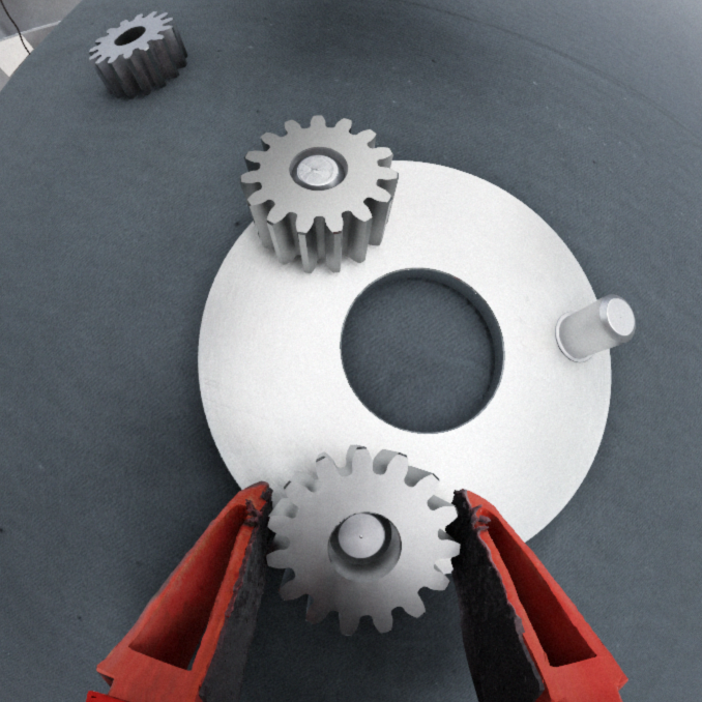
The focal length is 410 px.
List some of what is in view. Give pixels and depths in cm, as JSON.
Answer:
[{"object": "planetary gear", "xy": [342, 590], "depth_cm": 7.5}]

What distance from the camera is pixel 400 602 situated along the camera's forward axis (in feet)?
0.247

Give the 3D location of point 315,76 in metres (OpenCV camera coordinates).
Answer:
(-0.013, -0.123, 0.155)

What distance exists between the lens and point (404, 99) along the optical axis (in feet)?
0.502

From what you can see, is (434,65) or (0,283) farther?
(434,65)

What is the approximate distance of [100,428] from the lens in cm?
11.9

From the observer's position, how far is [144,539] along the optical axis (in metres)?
0.112

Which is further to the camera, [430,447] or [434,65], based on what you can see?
[434,65]

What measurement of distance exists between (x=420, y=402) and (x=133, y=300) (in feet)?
0.339

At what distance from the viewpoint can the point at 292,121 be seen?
10.7 centimetres

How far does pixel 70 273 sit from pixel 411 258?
12.5 centimetres

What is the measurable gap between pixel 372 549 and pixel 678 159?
9.77 inches

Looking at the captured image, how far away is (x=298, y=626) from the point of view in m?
0.108

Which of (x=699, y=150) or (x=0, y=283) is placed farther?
(x=699, y=150)

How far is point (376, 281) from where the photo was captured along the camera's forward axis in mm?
126

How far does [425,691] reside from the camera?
0.105 m

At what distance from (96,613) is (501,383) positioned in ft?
0.526

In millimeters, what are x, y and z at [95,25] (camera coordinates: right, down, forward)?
(-152, -218, 169)
